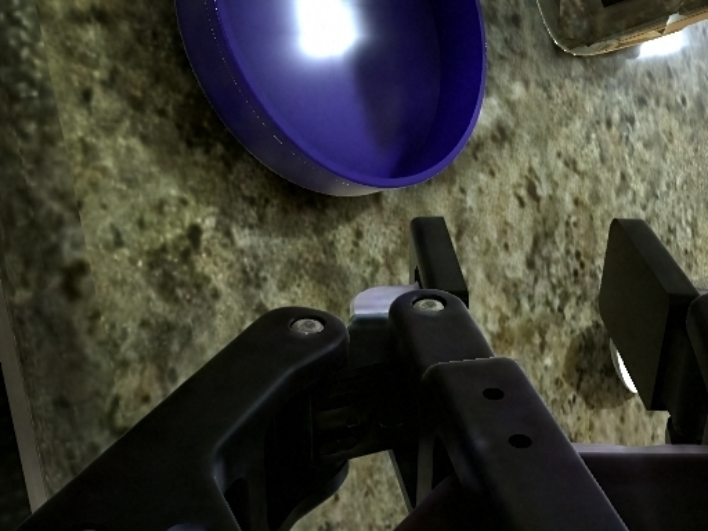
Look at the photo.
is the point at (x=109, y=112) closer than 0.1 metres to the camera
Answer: No
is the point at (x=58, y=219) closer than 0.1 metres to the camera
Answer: No
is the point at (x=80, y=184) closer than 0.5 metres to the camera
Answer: Yes
